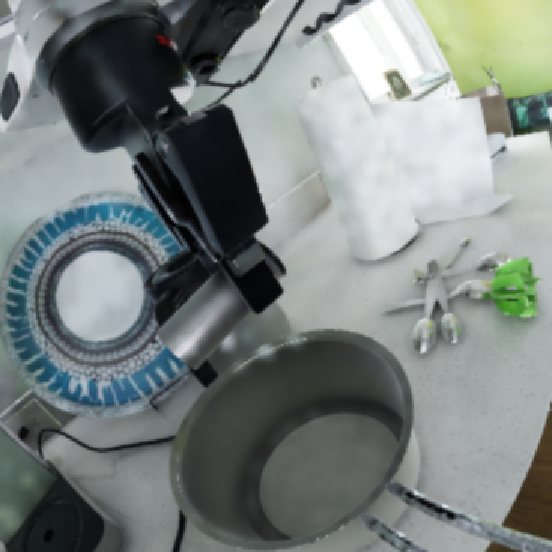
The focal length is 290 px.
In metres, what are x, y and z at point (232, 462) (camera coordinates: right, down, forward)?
(-0.037, 0.173, 0.233)

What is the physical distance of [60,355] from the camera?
394 mm

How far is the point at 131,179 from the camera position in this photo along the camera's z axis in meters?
0.554

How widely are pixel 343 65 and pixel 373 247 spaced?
2.915 feet

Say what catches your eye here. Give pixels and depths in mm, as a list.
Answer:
- silver pot (328,442): 243 mm
- white paper towel roll (397,155): 513 mm

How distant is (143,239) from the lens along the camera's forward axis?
1.711 ft

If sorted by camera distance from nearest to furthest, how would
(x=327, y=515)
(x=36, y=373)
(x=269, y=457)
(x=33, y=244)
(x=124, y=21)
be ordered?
(x=124, y=21)
(x=327, y=515)
(x=269, y=457)
(x=36, y=373)
(x=33, y=244)

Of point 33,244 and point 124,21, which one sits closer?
point 124,21

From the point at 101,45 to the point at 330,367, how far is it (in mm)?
278

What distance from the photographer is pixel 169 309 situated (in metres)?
0.290

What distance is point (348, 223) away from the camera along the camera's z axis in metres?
0.467

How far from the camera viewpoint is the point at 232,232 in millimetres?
119

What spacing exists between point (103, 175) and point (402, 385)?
24.69 inches

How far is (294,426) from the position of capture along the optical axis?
27.8 cm

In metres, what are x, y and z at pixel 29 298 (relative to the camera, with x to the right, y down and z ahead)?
(-0.445, 0.055, 0.404)

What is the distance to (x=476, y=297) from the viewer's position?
0.282m

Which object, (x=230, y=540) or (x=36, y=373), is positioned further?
(x=36, y=373)

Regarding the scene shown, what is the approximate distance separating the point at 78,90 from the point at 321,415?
0.320m
